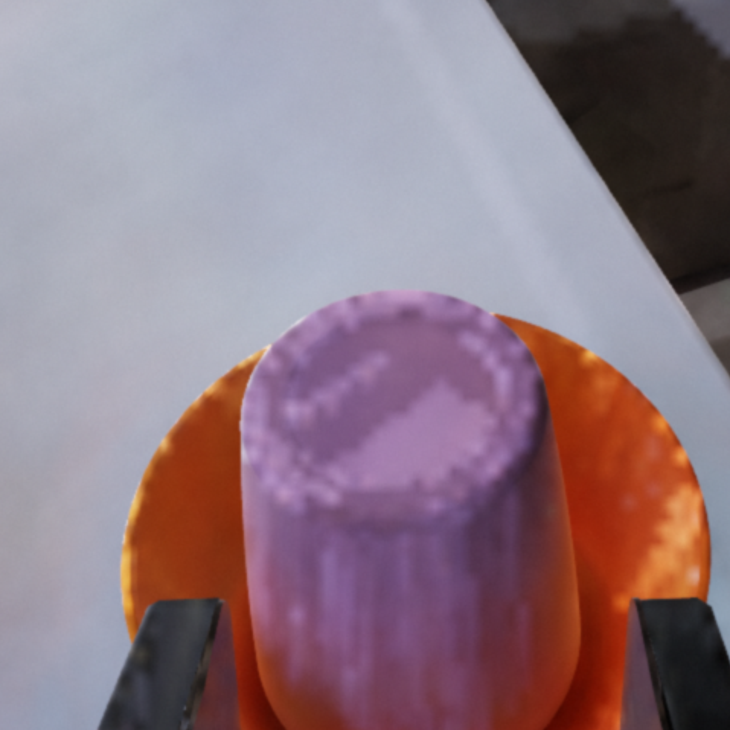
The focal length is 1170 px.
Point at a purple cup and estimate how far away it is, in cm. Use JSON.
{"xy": [421, 433], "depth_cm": 20.5}
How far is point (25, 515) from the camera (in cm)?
31.9
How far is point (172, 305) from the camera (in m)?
0.371
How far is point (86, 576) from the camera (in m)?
0.305
